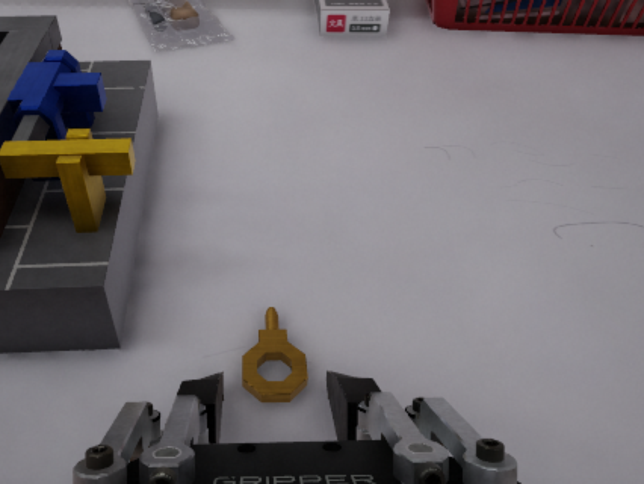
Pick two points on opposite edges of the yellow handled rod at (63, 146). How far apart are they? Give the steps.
Actual size ≈ 5.1 cm
Opposite edges: (1, 146), (132, 146)
Size in the image = 132 - 1 = 131 px
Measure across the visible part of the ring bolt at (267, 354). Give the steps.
Actual size ≈ 2.5 cm
Opposite edges: (243, 354), (304, 354)
Size in the image = 304 - 243 = 61 px
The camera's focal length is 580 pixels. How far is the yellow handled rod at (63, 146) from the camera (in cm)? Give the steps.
Distance from the camera = focal length · actual size / size in the image = 580 · 5.1 / 131 = 22.6 cm
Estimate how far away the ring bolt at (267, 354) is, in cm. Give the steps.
Distance from the camera = focal length · actual size / size in the image = 580 · 2.5 / 61 = 23.8 cm
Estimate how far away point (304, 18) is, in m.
0.510
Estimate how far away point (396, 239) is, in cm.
29.6
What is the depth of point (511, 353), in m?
0.244
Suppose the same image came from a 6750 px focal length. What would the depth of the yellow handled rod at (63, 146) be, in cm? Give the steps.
Distance from the camera = focal length · actual size / size in the image = 6750 · 5.1 / 131 = 262.8 cm
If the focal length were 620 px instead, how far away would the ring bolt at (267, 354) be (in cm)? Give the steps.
Distance from the camera = focal length · actual size / size in the image = 620 · 2.5 / 61 = 25.4 cm
